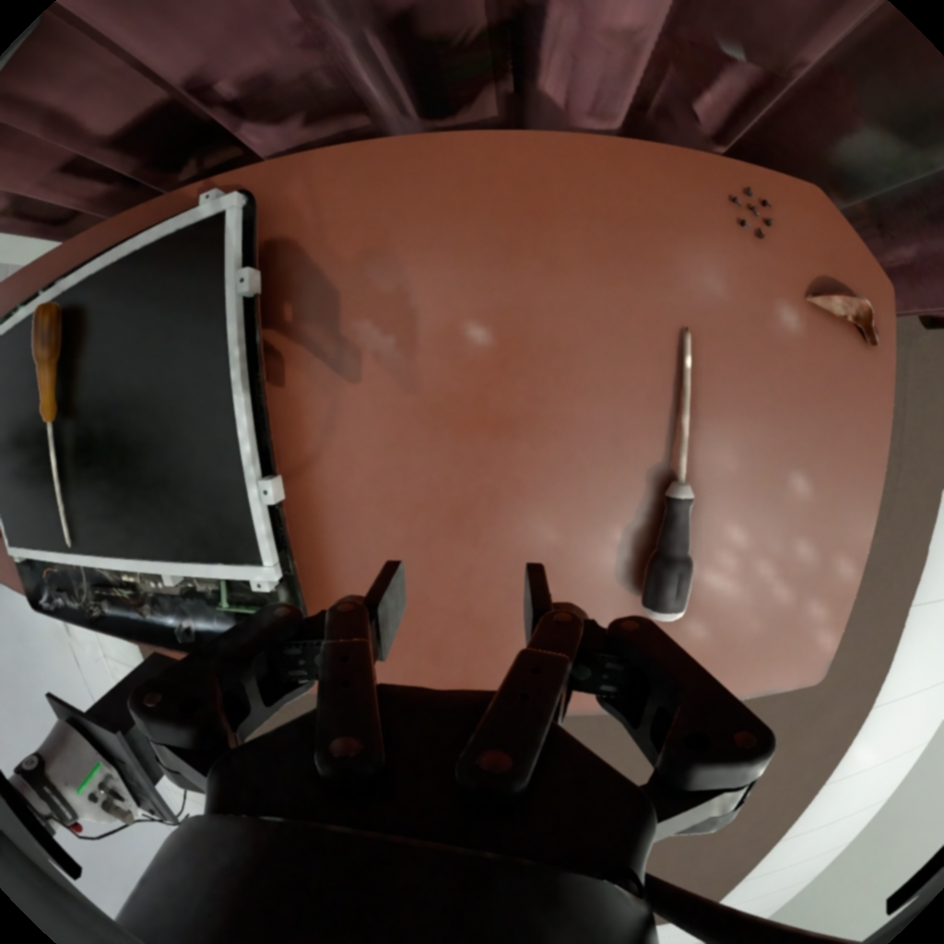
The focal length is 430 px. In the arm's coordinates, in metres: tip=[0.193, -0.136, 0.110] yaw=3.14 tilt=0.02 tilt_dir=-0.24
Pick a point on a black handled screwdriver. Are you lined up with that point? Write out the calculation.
Black handled screwdriver: pixel (673, 577)
Spot straight below the gripper: (482, 500)
Error right in the picture: about 0.122 m
Error up in the picture: about -0.039 m
Picture right, in the arm's axes = (cos(yaw), sin(yaw)) = (cos(3.14), sin(3.14)) = (-1.000, 0.002)
Picture up, in the arm's axes = (-sin(yaw), cos(yaw)) = (-0.002, -1.000)
Move = error right * picture right + error up * picture up = 0.122 * (-1.000, 0.002) + (-0.039) * (-0.002, -1.000) = (-0.122, 0.039) m
Goal = tip + move = (0.193, -0.136) + (-0.122, 0.039) = (0.071, -0.097) m
Distance to move = sqrt((-0.122)^2 + 0.039^2) = 0.128 m
Lined up (within 0.02 m)? 0.128 >= 0.02, so no
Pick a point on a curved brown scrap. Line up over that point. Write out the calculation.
Curved brown scrap: pixel (855, 311)
Spot straight below the gripper: (482, 500)
Error right in the picture: about 0.269 m
Error up in the picture: about 0.146 m
Picture right, in the arm's axes = (cos(yaw), sin(yaw)) = (cos(3.14), sin(3.14)) = (-1.000, 0.002)
Picture up, in the arm's axes = (-sin(yaw), cos(yaw)) = (-0.002, -1.000)
Move = error right * picture right + error up * picture up = 0.269 * (-1.000, 0.002) + 0.146 * (-0.002, -1.000) = (-0.269, -0.145) m
Goal = tip + move = (0.193, -0.136) + (-0.269, -0.145) = (-0.076, -0.281) m
Distance to move = sqrt((-0.269)^2 + (-0.145)^2) = 0.306 m
Lined up before moving (within 0.02 m)? 0.306 >= 0.02, so no
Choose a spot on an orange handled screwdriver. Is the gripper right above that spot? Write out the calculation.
Orange handled screwdriver: pixel (41, 344)
Spot straight below the gripper: (482, 500)
Error right in the picture: about -0.350 m
Error up in the picture: about 0.130 m
Picture right, in the arm's axes = (cos(yaw), sin(yaw)) = (cos(3.14), sin(3.14)) = (-1.000, 0.002)
Picture up, in the arm's axes = (-sin(yaw), cos(yaw)) = (-0.002, -1.000)
Move = error right * picture right + error up * picture up = -0.350 * (-1.000, 0.002) + 0.130 * (-0.002, -1.000) = (0.350, -0.131) m
Goal = tip + move = (0.193, -0.136) + (0.350, -0.131) = (0.543, -0.267) m
Distance to move = sqrt(0.350^2 + (-0.131)^2) = 0.374 m
Lined up (within 0.02 m)? 0.374 >= 0.02, so no
